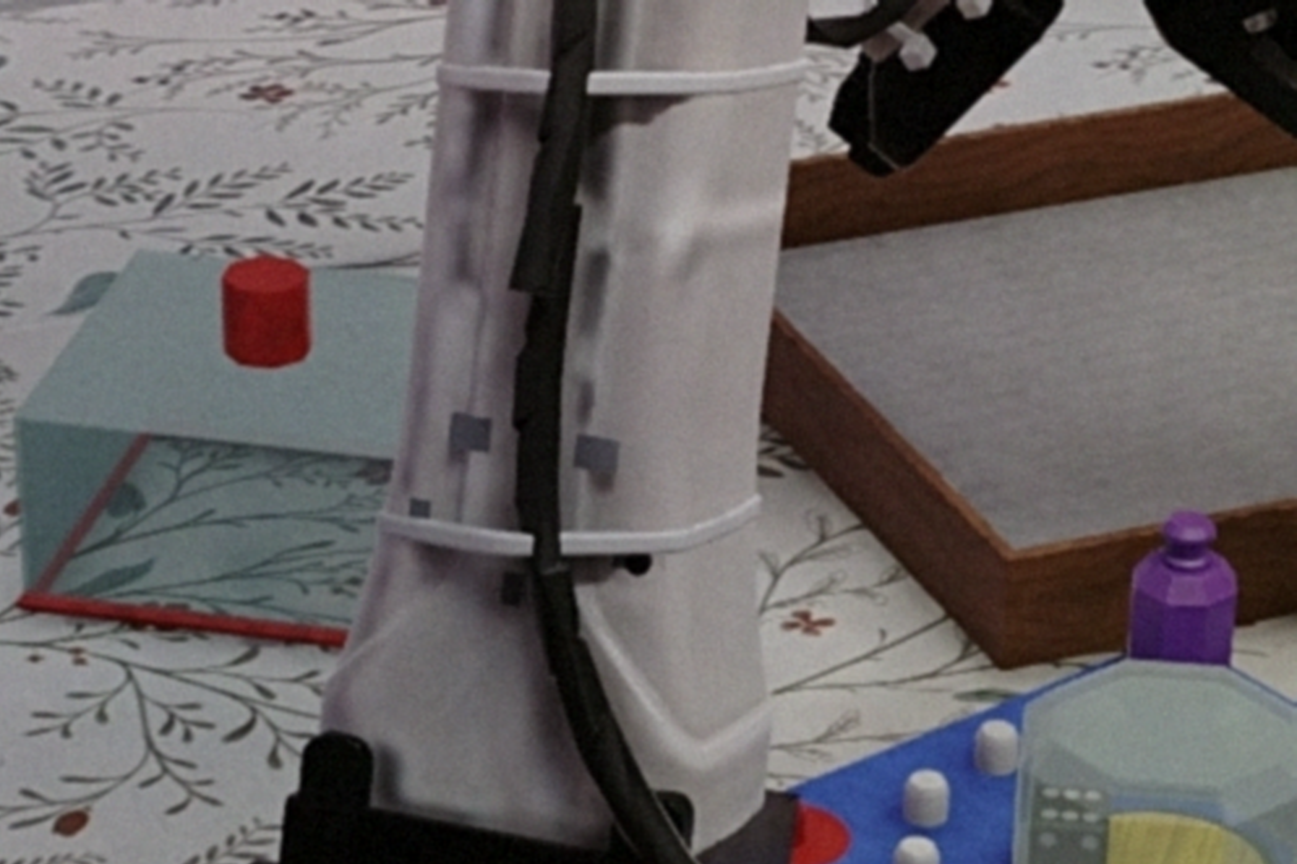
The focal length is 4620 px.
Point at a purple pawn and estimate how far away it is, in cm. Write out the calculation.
Pixel: (1180, 599)
Opposite edges: (1133, 583), (1236, 591)
Apparent span = √((1236 - 1133)² + (591 - 583)²) = 103 px
True span ≈ 2.2 cm
Distance = focal length × true span / apparent span = 4620 × 2.2 / 103 = 98.7 cm
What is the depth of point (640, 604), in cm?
69.4
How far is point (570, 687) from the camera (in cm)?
68.7
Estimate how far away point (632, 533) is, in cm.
69.1
